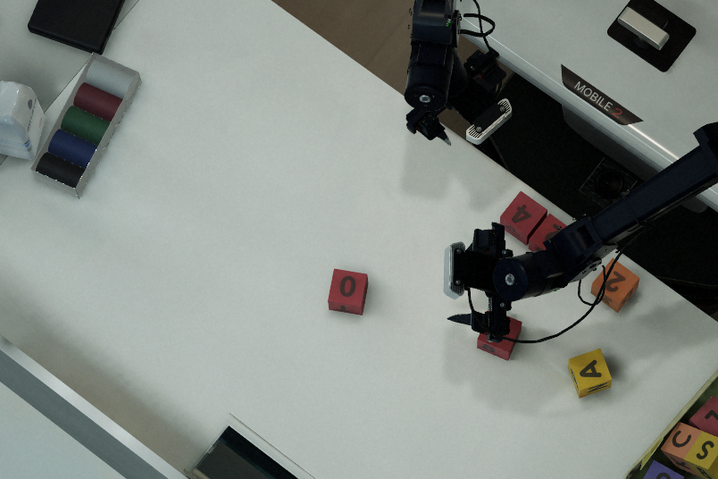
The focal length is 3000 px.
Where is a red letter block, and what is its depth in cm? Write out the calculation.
Location: (343, 290)
Edges: (329, 288), (365, 294)
Size in the image = sqrt((365 - 329)^2 + (294 - 288)^2) = 36 px
Real size: about 5.3 cm
Depth = focal length * real size / size in the image = 3000 * 5.3 / 36 = 441.7 cm
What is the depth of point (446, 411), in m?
4.333
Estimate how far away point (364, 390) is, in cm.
434.4
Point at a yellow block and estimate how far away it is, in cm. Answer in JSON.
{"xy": [707, 453], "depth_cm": 421.5}
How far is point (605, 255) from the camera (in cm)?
410.7
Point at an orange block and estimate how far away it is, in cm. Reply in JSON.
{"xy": [684, 442], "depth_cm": 425.3}
